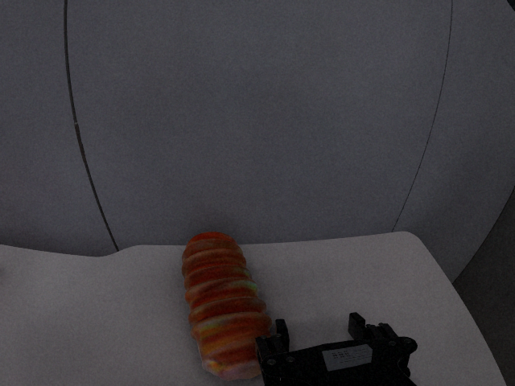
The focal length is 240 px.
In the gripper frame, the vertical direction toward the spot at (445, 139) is up.
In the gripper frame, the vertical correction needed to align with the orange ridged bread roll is 1 inch up.
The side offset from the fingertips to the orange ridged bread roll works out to 3 inches left.
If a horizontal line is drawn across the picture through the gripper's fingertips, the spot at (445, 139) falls above it.
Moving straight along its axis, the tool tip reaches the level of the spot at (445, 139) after 2 inches.
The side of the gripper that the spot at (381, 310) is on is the right.
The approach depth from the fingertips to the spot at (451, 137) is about 2 inches.
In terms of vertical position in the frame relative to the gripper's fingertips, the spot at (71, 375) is further down.
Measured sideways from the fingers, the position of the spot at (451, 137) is 8 inches right.
